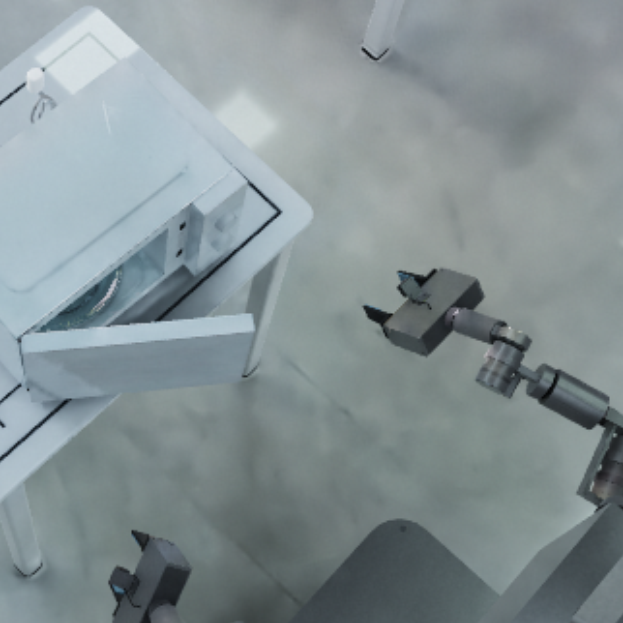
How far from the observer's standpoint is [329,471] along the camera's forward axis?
303.3 centimetres

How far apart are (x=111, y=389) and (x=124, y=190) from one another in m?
0.336

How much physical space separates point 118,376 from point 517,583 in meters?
0.715

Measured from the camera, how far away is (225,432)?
303.1cm

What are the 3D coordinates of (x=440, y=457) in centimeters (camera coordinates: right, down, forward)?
(29.7, 33.9, 308.3)

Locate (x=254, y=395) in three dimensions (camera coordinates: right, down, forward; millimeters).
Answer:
(-133, 196, 3075)

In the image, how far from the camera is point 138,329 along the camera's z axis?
6.538 ft

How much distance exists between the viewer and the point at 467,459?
309.1cm

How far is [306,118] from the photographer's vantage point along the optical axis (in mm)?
3369

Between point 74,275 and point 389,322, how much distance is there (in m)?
0.533

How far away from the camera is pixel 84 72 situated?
2438mm

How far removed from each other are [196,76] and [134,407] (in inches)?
35.09

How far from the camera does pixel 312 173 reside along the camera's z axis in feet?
10.874

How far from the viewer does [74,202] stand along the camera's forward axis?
205.5 centimetres
